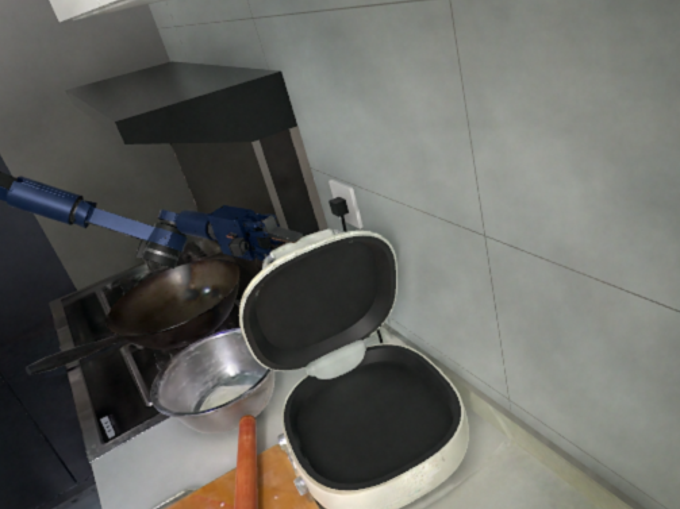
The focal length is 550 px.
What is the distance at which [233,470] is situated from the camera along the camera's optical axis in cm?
97.6

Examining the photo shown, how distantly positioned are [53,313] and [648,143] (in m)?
1.74

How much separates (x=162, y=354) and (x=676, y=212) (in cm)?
118.7

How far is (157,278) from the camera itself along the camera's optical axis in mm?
1456

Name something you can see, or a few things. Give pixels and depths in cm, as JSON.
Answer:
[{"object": "orange brown rolling pin", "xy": [246, 434], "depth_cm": 99.8}, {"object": "dark wok", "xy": [204, 300], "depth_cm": 144.9}, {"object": "cream electric griddle", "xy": [344, 423], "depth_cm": 95.7}, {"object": "black kitchen appliance", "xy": [216, 119], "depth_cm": 104.7}]

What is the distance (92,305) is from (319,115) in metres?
1.08

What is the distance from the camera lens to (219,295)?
1433 mm

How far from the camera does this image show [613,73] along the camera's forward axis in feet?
1.48

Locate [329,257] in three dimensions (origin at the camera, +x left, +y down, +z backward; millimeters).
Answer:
(15, 4, -898)

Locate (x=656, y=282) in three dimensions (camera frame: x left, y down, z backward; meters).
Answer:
(-0.309, 0.028, -0.504)

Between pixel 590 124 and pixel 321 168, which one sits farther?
pixel 321 168

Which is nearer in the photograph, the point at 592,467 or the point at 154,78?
the point at 592,467

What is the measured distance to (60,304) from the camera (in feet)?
5.93

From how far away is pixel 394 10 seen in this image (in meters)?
0.68

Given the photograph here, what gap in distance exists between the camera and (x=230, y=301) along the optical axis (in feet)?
4.22

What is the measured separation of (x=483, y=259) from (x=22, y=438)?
193.7cm

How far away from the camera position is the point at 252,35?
3.699ft
